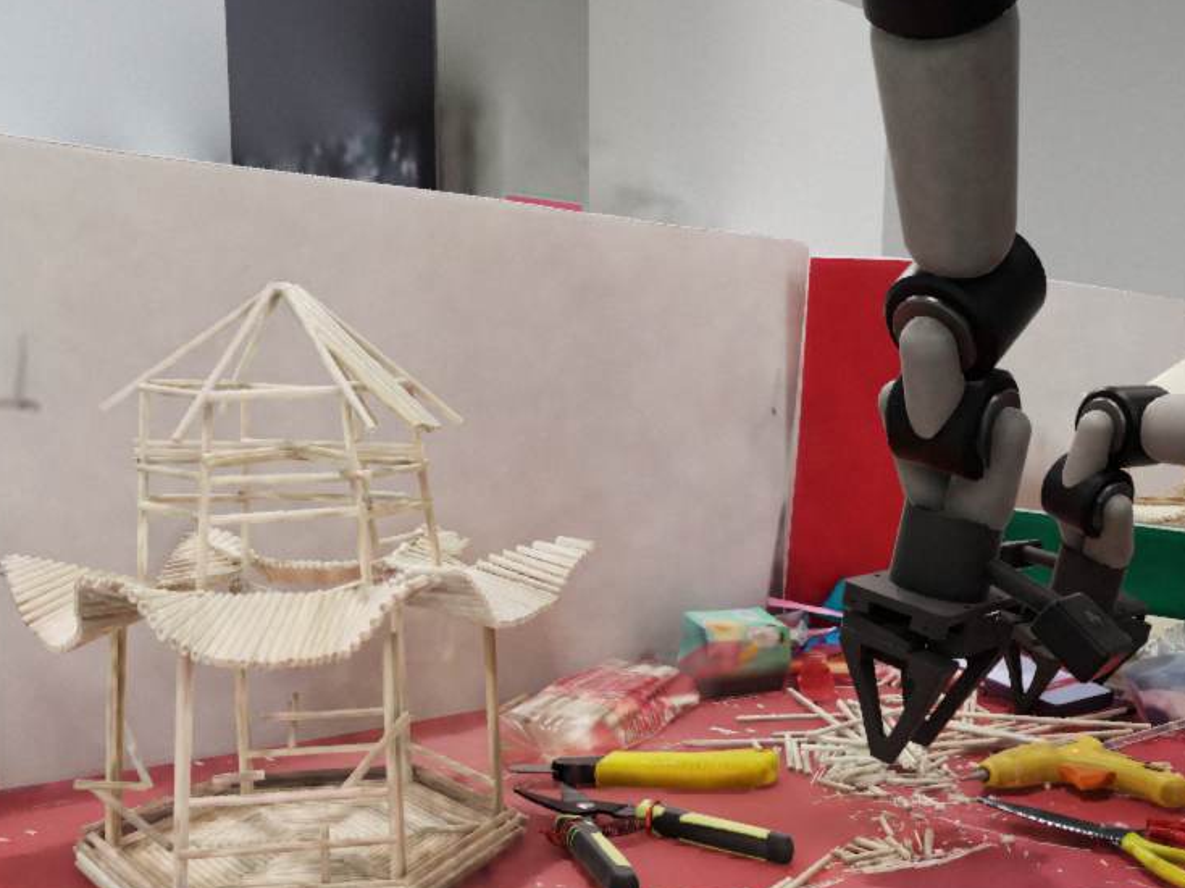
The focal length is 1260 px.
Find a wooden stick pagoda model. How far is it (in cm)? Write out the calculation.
Location: (268, 858)
Edge pixels: (79, 868), (431, 494)
Span in the image = √((431 - 79)² + (868 - 494)²) = 514 px
True span ≈ 27.0 cm
Depth = focal length · true span / span in the image = 1260 · 27.0 / 514 = 66.2 cm
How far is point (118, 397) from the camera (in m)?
0.659
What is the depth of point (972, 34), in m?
0.495
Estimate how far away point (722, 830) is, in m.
0.734
